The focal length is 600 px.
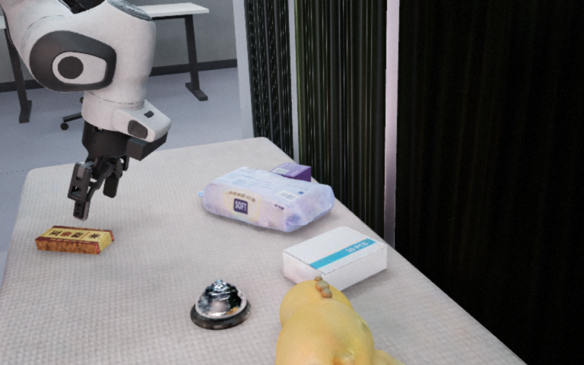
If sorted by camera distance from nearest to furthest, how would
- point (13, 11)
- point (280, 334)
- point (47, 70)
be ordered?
point (280, 334)
point (47, 70)
point (13, 11)

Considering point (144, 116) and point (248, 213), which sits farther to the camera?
point (248, 213)

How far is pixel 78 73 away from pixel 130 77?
0.077 m

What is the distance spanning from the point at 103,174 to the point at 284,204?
29.5 cm

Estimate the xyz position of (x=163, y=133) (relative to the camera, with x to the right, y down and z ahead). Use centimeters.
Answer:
(-19.5, -7.5, 91.0)

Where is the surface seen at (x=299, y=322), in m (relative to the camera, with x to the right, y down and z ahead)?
(0.008, 0.148, 0.631)

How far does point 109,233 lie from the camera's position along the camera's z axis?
3.349ft

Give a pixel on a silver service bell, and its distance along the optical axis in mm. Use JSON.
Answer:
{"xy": [211, 312], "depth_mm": 781}

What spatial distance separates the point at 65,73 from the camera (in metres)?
0.794

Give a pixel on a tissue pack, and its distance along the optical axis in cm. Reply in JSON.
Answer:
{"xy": [299, 198], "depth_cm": 102.7}

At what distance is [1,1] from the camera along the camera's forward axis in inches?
32.61

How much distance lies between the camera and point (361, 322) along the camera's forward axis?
0.647m

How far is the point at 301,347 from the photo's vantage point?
0.605 meters

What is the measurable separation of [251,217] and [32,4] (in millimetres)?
476

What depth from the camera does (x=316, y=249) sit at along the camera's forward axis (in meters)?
0.885

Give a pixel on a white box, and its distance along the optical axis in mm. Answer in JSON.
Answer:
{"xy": [356, 252], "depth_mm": 873}

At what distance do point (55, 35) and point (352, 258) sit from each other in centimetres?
50.0

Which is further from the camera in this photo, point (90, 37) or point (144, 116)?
point (144, 116)

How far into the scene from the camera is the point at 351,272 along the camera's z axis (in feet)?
2.813

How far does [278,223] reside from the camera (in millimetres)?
1022
